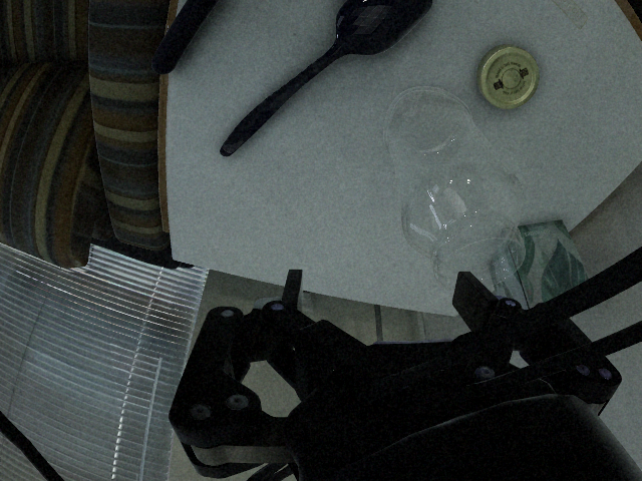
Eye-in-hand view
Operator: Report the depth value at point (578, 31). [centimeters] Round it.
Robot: about 16 cm
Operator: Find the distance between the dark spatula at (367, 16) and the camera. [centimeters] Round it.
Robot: about 17 cm
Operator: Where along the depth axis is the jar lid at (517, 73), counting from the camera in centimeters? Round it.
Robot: about 20 cm
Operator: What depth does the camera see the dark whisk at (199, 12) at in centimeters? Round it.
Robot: about 17 cm
